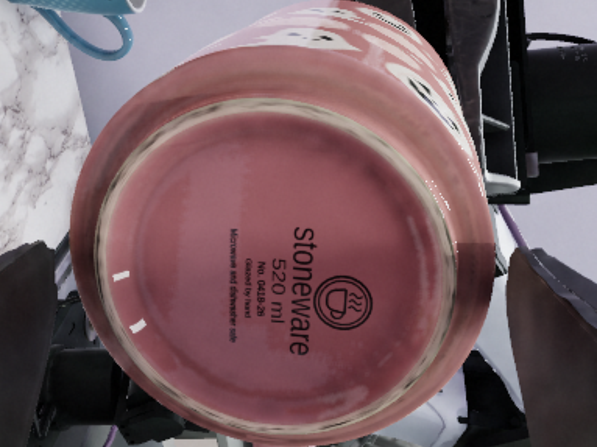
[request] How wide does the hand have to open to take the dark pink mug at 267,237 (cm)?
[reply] 8.7 cm
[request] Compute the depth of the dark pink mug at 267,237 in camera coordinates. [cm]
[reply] 15.2 cm
